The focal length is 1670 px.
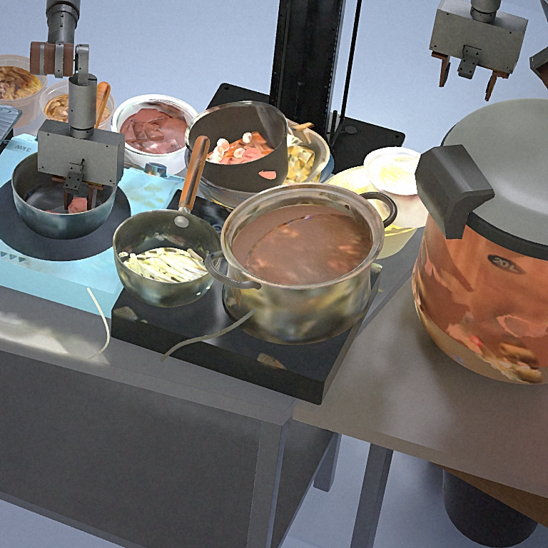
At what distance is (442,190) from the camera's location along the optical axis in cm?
267.2

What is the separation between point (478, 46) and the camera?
2.723 m

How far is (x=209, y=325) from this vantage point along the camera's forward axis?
9.324 feet

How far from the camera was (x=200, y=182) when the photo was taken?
306.0 centimetres

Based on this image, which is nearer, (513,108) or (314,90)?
(513,108)

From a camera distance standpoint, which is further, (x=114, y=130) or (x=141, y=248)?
(x=114, y=130)

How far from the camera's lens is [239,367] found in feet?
9.270

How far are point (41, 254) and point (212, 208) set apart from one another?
1.088 feet

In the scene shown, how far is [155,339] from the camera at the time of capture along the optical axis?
2.852 meters

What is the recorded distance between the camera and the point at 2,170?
3.057 meters

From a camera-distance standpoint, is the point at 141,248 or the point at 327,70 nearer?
the point at 141,248

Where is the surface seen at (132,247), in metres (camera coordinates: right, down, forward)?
(-0.248, -0.046, 2.922)

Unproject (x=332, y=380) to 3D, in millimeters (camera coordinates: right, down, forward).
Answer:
(99, 182, 2850)

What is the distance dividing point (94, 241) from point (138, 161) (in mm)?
256

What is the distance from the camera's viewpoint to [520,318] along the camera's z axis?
9.092 feet

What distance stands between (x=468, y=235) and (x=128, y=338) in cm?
61.4

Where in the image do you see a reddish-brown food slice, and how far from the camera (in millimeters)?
(144,118), 3201 millimeters

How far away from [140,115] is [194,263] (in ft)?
1.431
